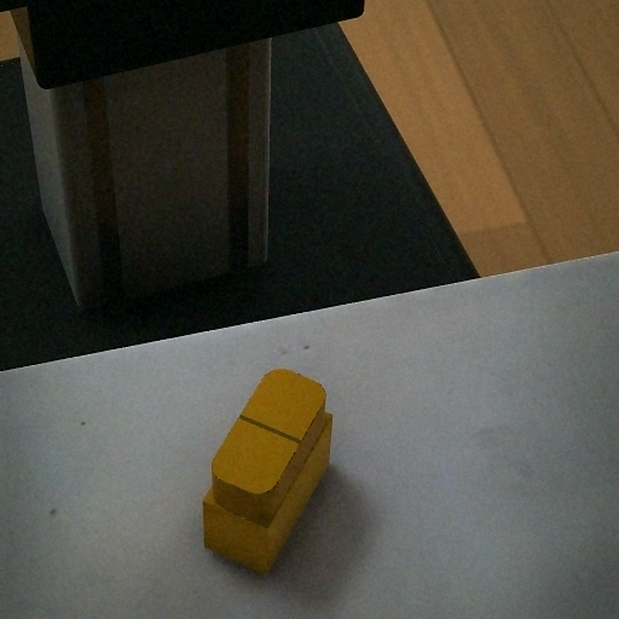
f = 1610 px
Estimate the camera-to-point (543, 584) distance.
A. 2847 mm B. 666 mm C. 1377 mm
B
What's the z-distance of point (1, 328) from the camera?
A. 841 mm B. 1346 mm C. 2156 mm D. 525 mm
B
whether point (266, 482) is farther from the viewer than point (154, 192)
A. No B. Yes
A
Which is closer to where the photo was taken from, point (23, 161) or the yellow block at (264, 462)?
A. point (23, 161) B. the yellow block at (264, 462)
B
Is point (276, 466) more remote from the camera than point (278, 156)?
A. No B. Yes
A
